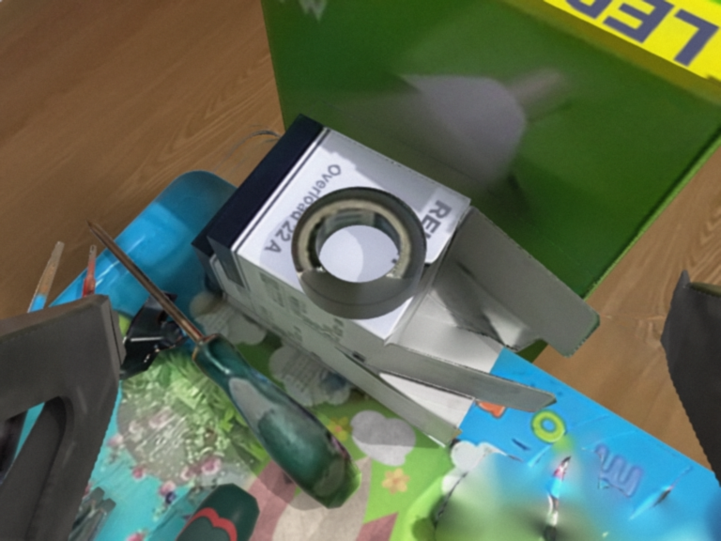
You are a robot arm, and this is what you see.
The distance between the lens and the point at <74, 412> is 83mm.
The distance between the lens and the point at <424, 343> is 287mm.
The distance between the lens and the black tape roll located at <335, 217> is 251mm.
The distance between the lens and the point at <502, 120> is 272mm.
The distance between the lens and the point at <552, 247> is 322mm.
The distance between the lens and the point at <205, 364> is 314mm.
